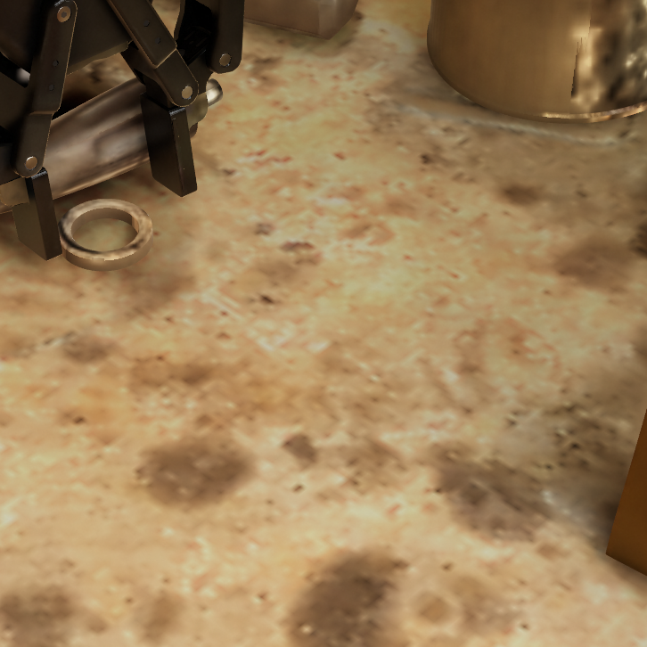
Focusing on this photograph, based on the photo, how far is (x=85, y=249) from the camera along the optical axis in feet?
3.20

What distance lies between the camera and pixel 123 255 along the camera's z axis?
974 mm

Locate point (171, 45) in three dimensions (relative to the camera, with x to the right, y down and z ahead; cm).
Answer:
(-5.5, -10.0, 94.6)

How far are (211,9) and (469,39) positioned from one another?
0.12 m

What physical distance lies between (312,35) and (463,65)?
68 millimetres

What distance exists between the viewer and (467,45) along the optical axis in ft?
3.42

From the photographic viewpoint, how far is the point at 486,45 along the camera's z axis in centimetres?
103.4

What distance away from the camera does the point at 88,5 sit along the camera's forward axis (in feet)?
3.03

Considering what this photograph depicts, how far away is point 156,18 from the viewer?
3.072 ft

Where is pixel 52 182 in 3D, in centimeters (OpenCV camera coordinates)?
(-10.2, -5.3, 98.5)

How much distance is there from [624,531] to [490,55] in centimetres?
25.0

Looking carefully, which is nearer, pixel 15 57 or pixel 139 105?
pixel 15 57

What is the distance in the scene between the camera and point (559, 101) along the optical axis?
103.7 cm

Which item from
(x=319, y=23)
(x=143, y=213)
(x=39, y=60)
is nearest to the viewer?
(x=39, y=60)

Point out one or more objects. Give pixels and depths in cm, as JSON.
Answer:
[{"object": "brown washer ring", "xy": [121, 209], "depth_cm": 99.4}]

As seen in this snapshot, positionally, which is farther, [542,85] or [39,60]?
[542,85]

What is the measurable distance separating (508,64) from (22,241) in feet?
0.68

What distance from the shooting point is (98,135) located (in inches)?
39.03
